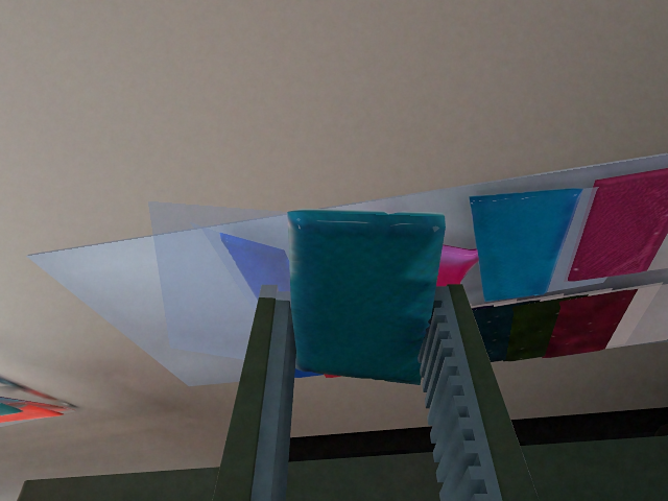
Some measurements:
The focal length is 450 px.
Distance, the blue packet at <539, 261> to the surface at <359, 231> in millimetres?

130

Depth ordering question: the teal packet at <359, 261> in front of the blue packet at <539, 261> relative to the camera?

yes

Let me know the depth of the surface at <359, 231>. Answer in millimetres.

75

